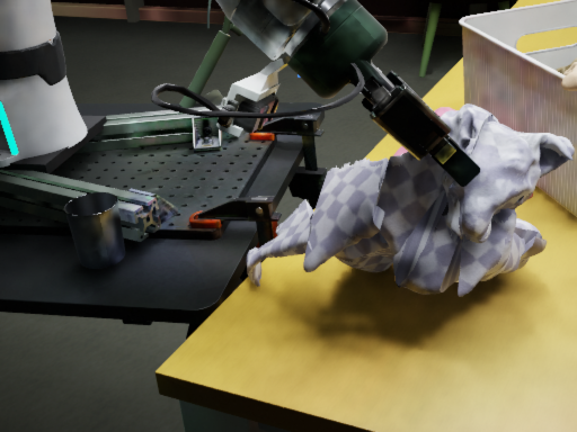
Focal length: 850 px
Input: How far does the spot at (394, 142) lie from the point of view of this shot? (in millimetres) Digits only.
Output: 1216
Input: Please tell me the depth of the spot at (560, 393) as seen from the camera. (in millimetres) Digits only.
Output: 714
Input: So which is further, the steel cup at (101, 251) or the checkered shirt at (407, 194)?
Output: steel cup
